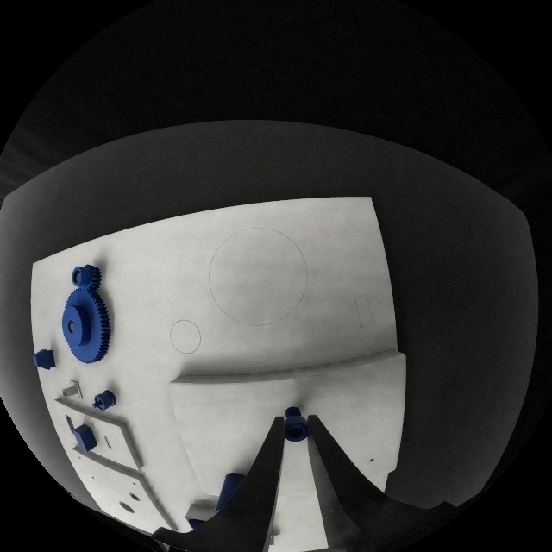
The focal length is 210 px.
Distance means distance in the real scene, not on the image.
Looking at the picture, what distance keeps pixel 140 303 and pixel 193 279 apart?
0.047 m

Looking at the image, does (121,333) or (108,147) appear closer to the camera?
(121,333)

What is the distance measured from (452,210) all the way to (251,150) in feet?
0.649

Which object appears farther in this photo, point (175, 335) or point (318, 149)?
point (318, 149)

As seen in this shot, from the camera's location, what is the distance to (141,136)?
0.518 ft

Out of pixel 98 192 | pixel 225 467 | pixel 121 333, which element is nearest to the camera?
pixel 225 467

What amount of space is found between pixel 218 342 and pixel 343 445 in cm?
10.7

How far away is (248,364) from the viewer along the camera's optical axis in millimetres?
119

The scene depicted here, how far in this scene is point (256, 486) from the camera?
44 mm

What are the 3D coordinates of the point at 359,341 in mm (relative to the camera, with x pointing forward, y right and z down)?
(121, 53, 42)

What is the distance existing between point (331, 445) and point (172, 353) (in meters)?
0.109

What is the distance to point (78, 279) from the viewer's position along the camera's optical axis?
109mm

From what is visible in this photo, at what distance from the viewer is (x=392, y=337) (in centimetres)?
12.1

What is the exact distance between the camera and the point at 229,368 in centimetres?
11.9

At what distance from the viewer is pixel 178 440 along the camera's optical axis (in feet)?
0.358

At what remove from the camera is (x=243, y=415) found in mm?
102

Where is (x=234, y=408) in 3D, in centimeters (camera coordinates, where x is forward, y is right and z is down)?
(10.2, -2.4, 7.7)
